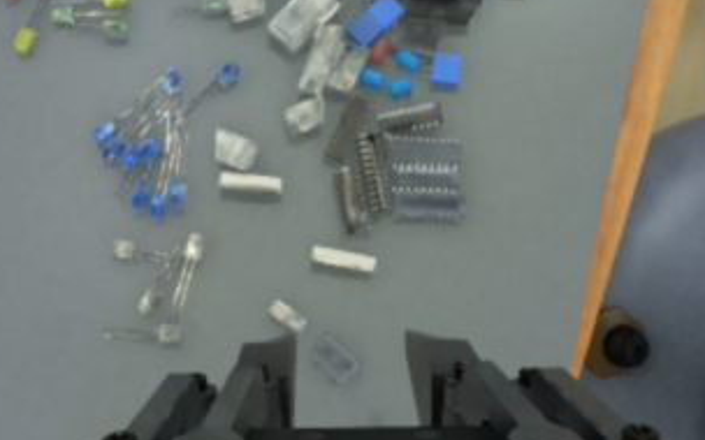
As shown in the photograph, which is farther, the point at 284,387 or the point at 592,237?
the point at 592,237

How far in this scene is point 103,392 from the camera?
0.281 m

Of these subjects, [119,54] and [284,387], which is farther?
[119,54]

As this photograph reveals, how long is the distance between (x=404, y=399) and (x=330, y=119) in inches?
3.99

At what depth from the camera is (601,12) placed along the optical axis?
285mm

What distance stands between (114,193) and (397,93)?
0.348 feet

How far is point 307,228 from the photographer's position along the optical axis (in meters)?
0.283

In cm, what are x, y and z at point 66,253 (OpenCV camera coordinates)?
(-10.4, 1.2, 28.4)

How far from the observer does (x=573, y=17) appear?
285mm

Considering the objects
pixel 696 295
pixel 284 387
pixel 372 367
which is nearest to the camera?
pixel 284 387

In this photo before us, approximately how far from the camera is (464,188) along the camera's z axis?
283 mm

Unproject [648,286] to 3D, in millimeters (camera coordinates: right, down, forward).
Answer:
(266, 59, 744)

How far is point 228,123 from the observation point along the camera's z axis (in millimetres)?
286

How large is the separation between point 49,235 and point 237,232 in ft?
0.227

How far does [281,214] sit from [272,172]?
0.050 ft

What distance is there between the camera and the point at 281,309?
0.278 metres

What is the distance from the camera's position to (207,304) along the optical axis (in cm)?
28.2
